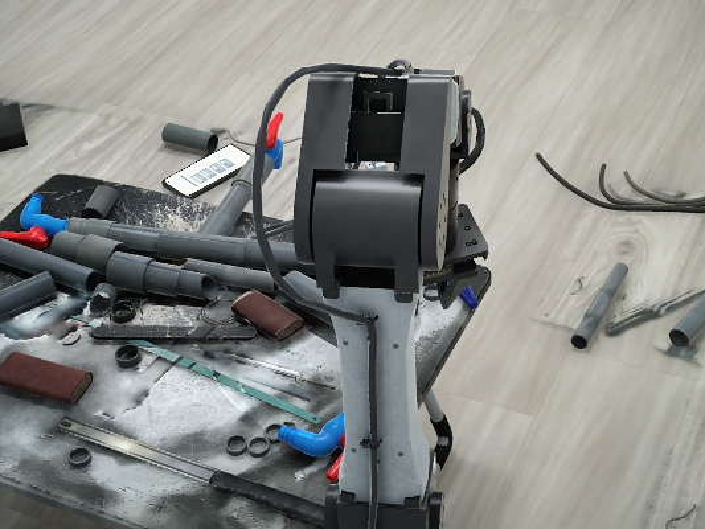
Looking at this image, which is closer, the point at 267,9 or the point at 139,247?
the point at 139,247

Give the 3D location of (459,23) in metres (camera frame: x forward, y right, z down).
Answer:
(2.329, 0.209, -0.470)

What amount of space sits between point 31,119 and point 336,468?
127.6 centimetres

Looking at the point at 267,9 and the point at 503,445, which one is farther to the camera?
the point at 267,9

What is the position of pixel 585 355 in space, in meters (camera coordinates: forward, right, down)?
(1.593, 0.310, 0.121)

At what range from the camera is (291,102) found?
214.3 cm

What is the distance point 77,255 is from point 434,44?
1.104m

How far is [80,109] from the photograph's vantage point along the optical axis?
7.138 feet

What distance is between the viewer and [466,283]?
3.684 ft

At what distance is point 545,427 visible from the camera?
4.913ft

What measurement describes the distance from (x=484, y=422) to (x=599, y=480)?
164 mm

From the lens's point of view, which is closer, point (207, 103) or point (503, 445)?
point (503, 445)

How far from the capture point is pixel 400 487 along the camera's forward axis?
0.860 meters

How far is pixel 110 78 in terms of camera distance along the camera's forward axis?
2.254m

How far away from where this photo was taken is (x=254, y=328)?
4.199 ft

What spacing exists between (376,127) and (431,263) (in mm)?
101

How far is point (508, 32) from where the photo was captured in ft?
7.505
